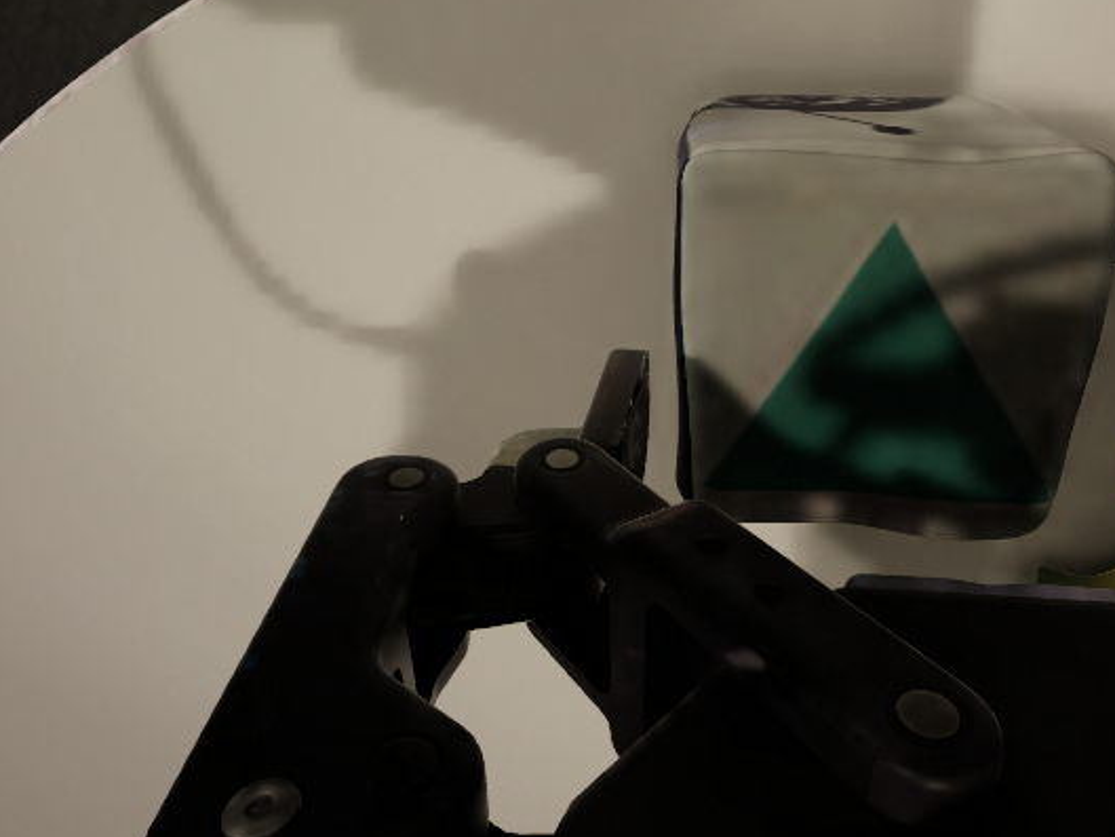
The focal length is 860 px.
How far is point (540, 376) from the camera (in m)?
0.257
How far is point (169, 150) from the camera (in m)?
0.234
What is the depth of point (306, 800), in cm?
6.5
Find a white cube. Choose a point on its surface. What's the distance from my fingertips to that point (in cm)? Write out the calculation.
Where the fingertips would meet: pixel (876, 378), depth ~ 16.5 cm
White cube: pixel (926, 376), depth ~ 16.3 cm
Ahead = object depth - fingertip depth = 16.3 - 16.5 = -0.2 cm
Right of the fingertips ~ 0.9 cm
Down from the fingertips ~ 0.0 cm
Total distance = sqrt(ahead**2 + right**2 + down**2) = sqrt((-0.2)**2 + 0.9**2 + 0.0**2) = 0.9 cm
